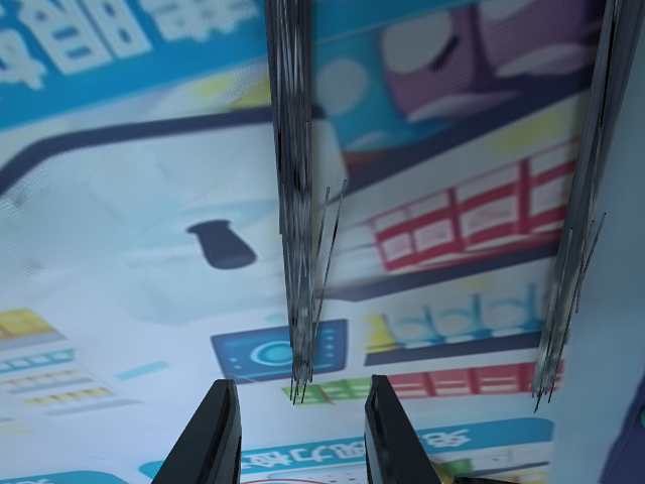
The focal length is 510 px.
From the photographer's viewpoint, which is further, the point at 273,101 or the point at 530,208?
the point at 530,208

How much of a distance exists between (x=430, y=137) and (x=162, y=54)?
2.76 inches

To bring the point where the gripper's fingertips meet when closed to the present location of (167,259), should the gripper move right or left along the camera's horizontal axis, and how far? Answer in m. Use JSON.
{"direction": "left", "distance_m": 0.048}

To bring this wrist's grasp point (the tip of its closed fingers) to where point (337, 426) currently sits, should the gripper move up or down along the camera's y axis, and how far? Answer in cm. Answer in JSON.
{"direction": "down", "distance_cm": 6.3}

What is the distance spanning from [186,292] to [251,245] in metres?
0.037

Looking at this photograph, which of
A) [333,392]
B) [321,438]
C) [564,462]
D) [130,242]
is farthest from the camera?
[564,462]

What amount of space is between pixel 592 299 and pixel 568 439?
14.6 cm

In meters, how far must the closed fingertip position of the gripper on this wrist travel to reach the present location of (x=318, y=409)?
0.153

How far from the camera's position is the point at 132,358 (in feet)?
0.726

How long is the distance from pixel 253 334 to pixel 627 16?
16.1cm

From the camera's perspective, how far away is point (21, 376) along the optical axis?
0.232 m

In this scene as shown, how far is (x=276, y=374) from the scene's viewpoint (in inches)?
9.21

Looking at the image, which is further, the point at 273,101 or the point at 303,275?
the point at 303,275

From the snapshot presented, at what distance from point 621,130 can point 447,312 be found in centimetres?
9.0

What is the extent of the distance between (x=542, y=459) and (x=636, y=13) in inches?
11.55

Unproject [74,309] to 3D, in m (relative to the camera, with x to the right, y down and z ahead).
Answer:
(-0.094, 0.025, 0.193)

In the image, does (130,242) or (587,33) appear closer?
(587,33)

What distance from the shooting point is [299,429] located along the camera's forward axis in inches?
11.07

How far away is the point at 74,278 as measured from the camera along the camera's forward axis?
179 millimetres

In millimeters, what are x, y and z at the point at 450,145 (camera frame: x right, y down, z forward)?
(35, -26, 139)

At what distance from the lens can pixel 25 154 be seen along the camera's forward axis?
0.455 feet

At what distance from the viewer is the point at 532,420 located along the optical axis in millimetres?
278

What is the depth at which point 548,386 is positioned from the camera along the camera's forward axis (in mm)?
247

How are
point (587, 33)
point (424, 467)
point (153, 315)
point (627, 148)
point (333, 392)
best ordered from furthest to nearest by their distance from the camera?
point (333, 392)
point (153, 315)
point (627, 148)
point (587, 33)
point (424, 467)

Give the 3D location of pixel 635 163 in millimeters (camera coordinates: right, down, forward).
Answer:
(88, -22, 144)

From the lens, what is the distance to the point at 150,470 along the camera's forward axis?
0.327 metres

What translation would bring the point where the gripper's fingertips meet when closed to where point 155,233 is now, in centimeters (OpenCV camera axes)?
(-4.9, -4.0, 4.4)
